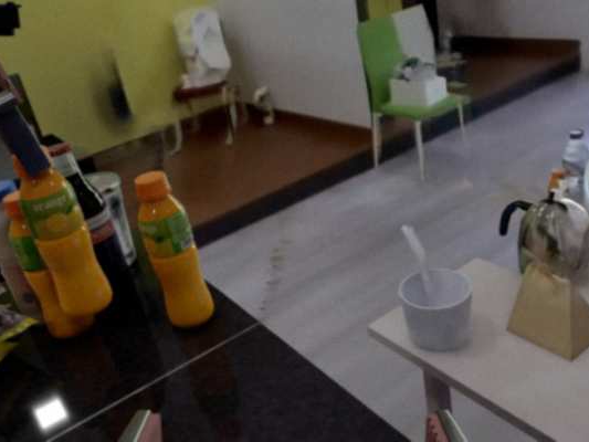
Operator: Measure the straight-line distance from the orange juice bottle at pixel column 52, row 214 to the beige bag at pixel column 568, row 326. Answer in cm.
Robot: 92.8 cm.
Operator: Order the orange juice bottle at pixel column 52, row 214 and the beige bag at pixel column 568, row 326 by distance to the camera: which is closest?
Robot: The orange juice bottle.
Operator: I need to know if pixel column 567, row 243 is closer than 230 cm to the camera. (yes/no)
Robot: Yes.
